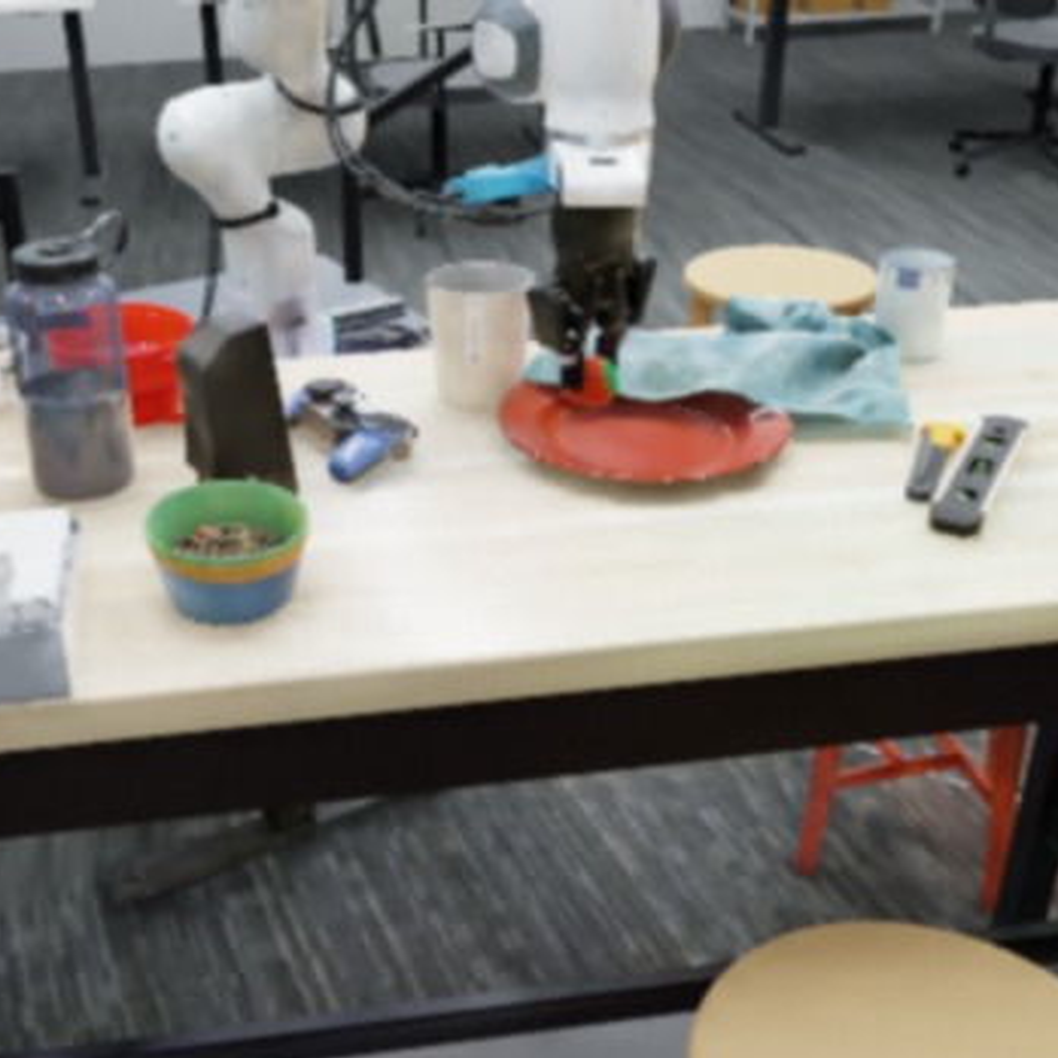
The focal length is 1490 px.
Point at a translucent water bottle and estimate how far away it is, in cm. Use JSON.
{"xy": [59, 348], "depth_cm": 117.5}
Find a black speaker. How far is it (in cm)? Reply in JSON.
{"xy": [220, 430], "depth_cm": 116.6}
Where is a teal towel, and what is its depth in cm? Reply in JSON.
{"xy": [849, 381], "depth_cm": 138.4}
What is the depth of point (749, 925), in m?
2.159
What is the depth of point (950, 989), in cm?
117.7
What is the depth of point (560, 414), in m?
1.375
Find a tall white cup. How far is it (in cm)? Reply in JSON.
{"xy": [472, 375], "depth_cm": 136.5}
